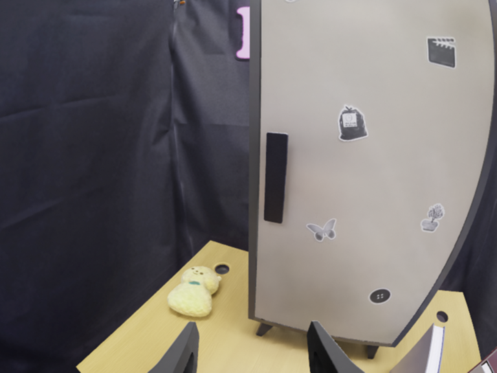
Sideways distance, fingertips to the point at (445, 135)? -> Right 10.9 in.
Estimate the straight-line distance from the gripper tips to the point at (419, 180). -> 12.4 in.
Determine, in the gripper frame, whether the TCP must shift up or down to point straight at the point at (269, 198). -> Down.
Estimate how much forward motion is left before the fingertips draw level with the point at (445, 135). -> 7.2 in.
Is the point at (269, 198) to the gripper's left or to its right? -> Right.
